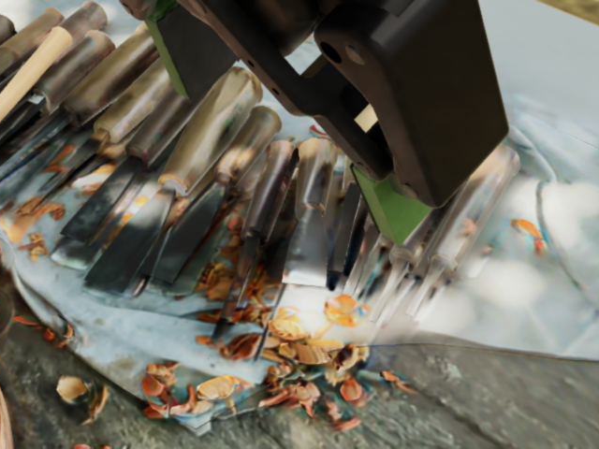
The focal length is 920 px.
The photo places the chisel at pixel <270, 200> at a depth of 74.5 centimeters.
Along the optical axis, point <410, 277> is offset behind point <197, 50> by 41.6 centimeters.
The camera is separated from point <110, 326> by 68.2 centimeters.
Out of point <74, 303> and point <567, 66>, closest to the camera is point <74, 303>.
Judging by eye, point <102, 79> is 85.1 centimeters from the camera.
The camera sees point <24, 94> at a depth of 83.8 centimeters.
